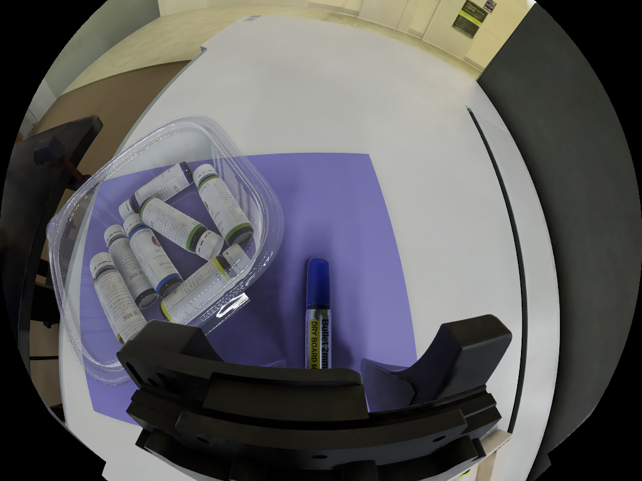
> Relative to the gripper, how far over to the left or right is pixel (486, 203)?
right: 0.235 m
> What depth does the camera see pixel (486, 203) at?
0.253 m
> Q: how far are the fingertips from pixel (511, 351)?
0.255 m
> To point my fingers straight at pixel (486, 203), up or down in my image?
up
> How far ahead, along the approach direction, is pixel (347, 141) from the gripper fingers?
0.155 m
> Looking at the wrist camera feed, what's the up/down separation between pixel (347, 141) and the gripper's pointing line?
up: 0.164 m
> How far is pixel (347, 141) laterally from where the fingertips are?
right: 0.029 m
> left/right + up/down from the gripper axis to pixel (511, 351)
right: 0.245 m / down: 0.065 m
